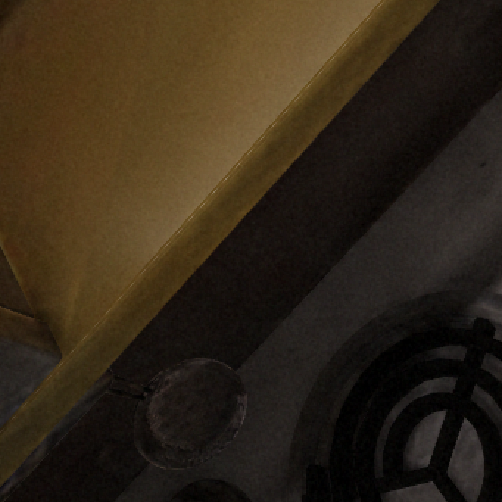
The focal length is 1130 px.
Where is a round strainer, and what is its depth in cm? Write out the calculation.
Pixel: (212, 408)
Edges: (131, 425), (247, 401)
Size in the image = sqrt((247 - 131)^2 + (425 - 401)^2) = 118 px
True size: about 4.1 cm
Distance = focal length * true size / size in the image = 1130 * 4.1 / 118 = 39.3 cm
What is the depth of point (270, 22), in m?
0.180
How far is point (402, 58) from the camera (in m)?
0.414
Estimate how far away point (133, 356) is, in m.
0.445
